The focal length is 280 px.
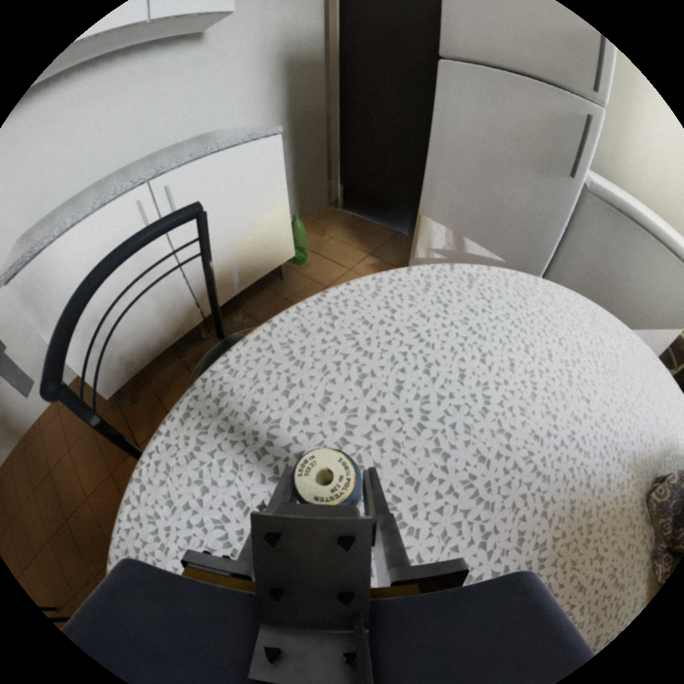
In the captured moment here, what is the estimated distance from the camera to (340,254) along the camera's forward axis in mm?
1718

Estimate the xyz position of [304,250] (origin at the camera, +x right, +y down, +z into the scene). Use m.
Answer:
(-0.218, -0.540, 1.563)

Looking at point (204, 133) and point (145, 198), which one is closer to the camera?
point (145, 198)

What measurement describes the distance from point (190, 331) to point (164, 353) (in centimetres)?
18.4

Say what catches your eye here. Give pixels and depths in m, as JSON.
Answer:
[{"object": "black chair", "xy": [91, 282], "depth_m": 0.299}]

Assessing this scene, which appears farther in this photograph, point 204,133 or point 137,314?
point 204,133

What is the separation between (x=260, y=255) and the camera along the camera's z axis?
123.0cm

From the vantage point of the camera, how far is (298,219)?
142.4 cm

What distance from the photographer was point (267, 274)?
1.59 metres

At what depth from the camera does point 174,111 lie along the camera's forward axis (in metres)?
0.86

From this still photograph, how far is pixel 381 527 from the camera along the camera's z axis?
0.10 m

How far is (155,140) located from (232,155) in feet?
1.95

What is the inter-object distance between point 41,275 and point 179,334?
2.160ft

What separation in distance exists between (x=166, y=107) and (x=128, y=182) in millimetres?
728

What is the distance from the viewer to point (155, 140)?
0.89 m

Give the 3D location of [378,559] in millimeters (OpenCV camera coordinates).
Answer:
(16, 93, 93)

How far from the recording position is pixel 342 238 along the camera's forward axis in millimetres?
1840

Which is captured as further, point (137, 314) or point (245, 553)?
point (137, 314)
